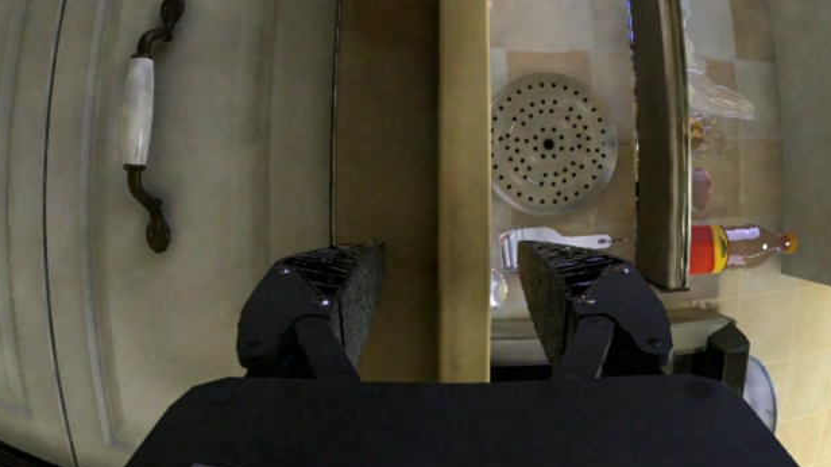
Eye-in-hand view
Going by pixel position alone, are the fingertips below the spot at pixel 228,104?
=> yes
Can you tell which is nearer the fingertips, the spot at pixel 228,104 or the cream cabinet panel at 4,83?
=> spot at pixel 228,104
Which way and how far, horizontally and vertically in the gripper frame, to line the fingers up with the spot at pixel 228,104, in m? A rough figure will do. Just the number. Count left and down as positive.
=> [+0.12, -0.05]
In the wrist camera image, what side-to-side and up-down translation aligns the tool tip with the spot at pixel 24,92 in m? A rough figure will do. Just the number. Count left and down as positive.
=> [+0.29, -0.07]
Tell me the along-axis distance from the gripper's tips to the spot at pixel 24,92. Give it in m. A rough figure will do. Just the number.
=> 0.08
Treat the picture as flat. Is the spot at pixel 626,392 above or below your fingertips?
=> below
